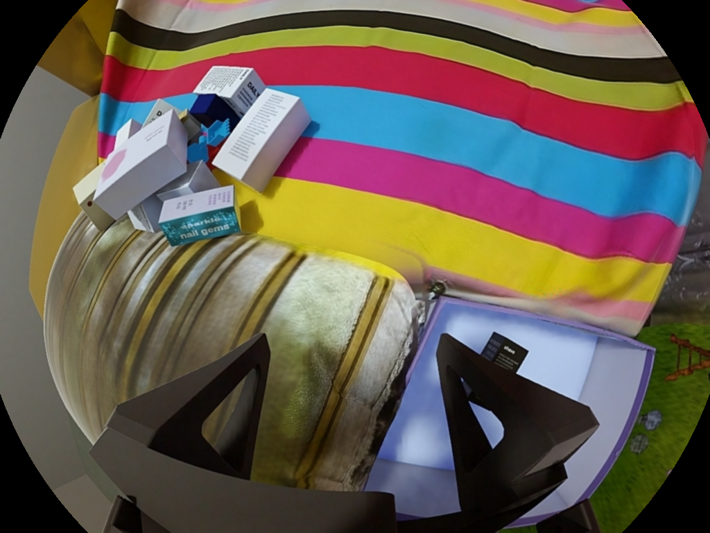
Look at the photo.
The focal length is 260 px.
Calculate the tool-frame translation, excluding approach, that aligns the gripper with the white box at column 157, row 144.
Left 15.2 centimeters; up 10.4 centimeters
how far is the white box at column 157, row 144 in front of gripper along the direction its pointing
Around 8.4 centimeters
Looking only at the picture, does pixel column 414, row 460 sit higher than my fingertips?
No
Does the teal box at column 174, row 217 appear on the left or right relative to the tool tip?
Left
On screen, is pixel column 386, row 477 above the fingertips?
No
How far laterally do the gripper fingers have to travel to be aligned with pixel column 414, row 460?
Right 8.4 centimeters
